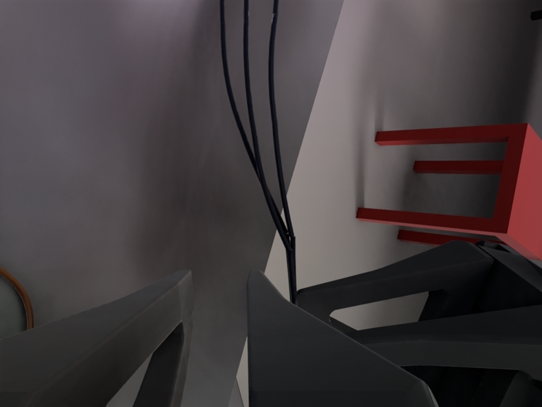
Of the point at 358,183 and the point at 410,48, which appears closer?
the point at 358,183

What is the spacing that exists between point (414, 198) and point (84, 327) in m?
1.728

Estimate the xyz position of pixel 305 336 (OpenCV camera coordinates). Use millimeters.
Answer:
(5, 18, 66)

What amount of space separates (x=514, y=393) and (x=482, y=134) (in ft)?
4.101

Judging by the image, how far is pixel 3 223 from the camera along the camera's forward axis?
0.446 feet

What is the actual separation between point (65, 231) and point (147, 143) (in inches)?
1.58

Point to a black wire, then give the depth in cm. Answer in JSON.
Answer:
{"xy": [289, 254], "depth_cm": 15.8}

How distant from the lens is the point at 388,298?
177 millimetres

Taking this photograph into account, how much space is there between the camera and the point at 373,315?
157.7cm

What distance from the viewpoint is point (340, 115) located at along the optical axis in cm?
139.5

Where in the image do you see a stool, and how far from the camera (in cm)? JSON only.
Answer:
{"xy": [523, 189], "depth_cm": 120.1}

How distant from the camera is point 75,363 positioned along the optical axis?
5.6 cm

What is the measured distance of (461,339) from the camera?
13.8cm

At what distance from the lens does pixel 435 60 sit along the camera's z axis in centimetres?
174.8

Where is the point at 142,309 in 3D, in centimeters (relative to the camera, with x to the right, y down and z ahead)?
(-2.2, 1.8, 8.1)

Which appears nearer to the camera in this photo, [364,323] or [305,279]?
[305,279]

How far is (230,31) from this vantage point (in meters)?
0.187

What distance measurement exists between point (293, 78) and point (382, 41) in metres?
1.424

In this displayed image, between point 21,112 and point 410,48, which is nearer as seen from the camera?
point 21,112
